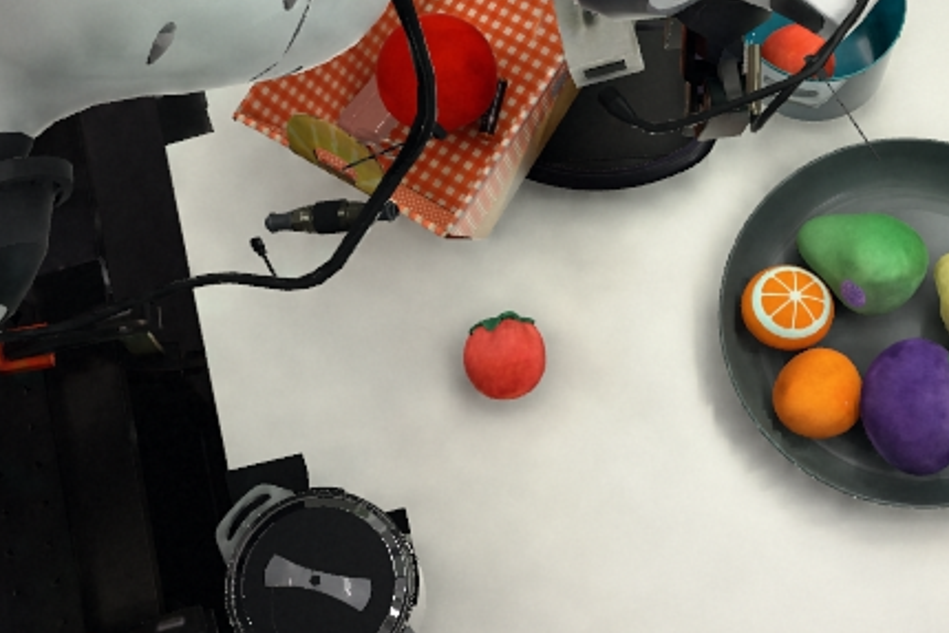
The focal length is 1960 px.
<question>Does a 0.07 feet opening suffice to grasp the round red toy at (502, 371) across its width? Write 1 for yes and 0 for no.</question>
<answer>0</answer>
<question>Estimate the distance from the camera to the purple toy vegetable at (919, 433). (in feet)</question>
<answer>4.0 feet</answer>
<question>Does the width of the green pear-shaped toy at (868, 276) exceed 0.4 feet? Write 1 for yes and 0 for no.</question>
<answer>0</answer>
